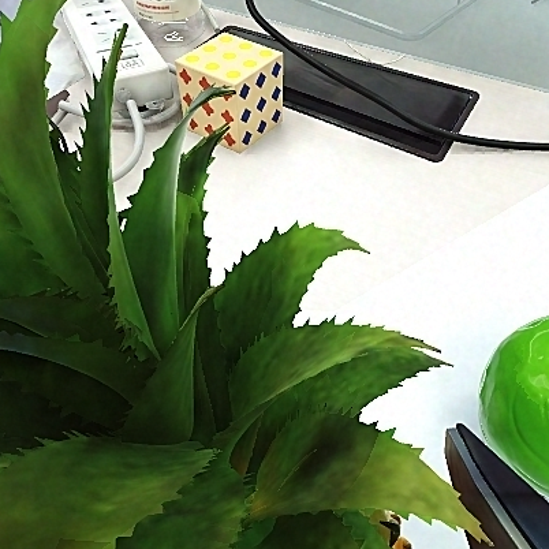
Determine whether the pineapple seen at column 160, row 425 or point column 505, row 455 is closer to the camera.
the pineapple seen at column 160, row 425
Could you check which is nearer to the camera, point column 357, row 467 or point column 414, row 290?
point column 357, row 467
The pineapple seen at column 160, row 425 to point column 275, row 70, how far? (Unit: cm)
36.6 cm
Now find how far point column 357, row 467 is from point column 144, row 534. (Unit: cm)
3.0 cm
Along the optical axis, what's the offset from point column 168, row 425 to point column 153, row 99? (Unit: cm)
34.4 cm
